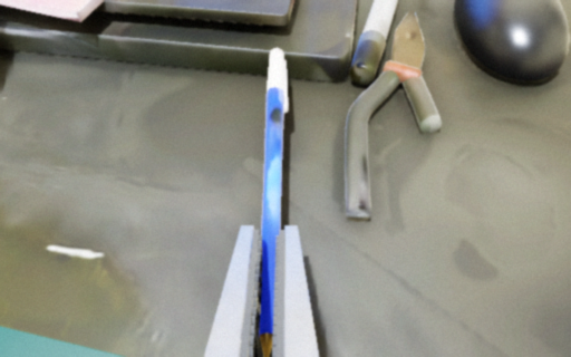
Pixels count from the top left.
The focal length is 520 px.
(1) Which is closest to the camera between the marker @ x=376, y=19 and the surface at x=236, y=340? Reply in plain English.
Solution: The surface at x=236, y=340 is closer to the camera.
(2) what depth is the pliers @ x=369, y=99 at
A rough figure will do. Reply in plain English.
Solution: Approximately 26 cm.
(3) So how far away from us is the surface at x=75, y=8 in this picture? A rough figure will do. Reply in plain English.
Solution: Roughly 27 cm from the viewpoint.
(4) What's the range from the camera to the surface at x=294, y=306? A rough figure will do. Reply in plain English.
Solution: Somewhere near 14 cm.
(5) Depth estimate for the surface at x=418, y=58, please. A rough figure will do. Reply in plain English.
Solution: Estimated at 29 cm.
